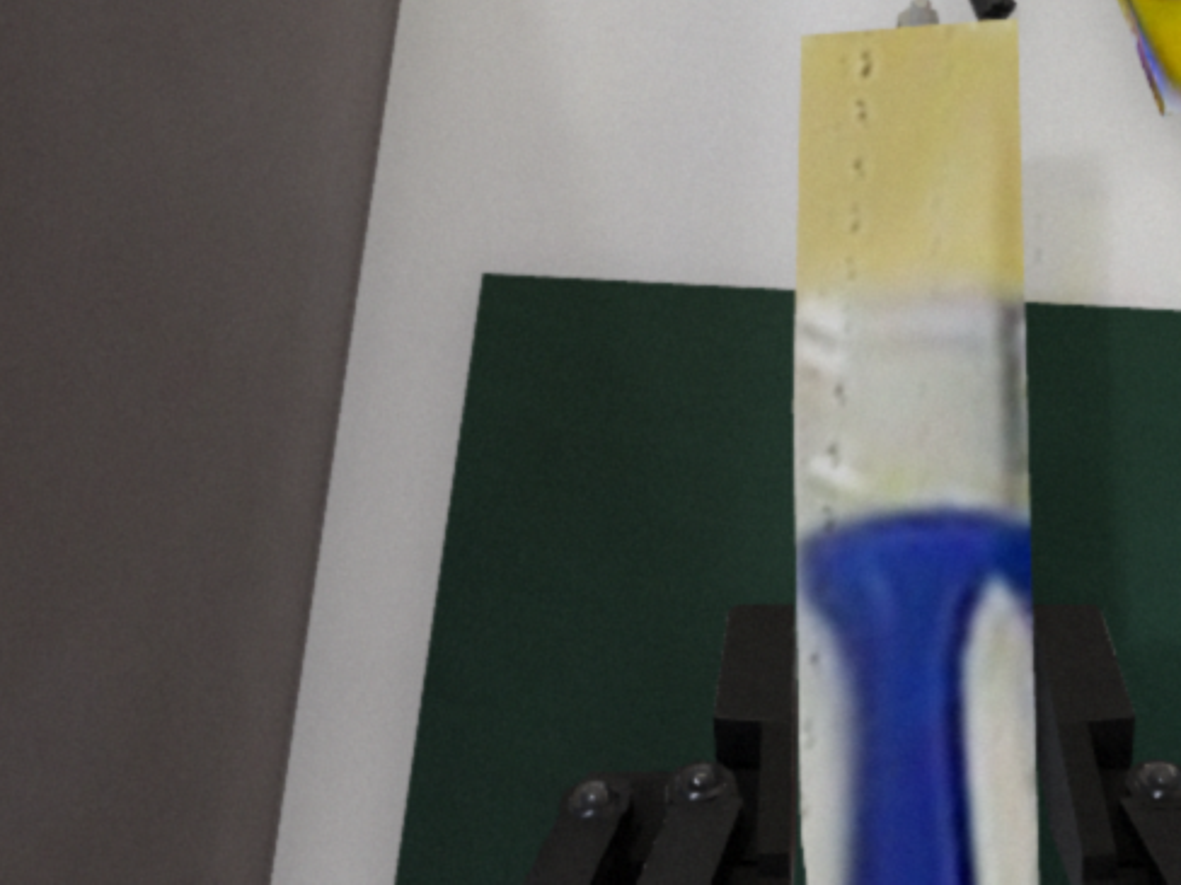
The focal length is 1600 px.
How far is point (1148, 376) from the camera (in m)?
0.25
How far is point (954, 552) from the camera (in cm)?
18.3
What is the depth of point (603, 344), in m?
0.25
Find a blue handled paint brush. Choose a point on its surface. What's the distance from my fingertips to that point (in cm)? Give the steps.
Where the fingertips would meet: at (913, 667), depth ≈ 18.1 cm
Blue handled paint brush: at (920, 165), depth ≈ 20.5 cm
Forward = object depth - fingertip depth = 20.5 - 18.1 = 2.4 cm
Right of the fingertips ≈ 0.3 cm
Down from the fingertips ≈ -5.9 cm
Distance = √(forward² + right² + down²) = √(2.4² + 0.3² + (-5.9)²) = 6.4 cm
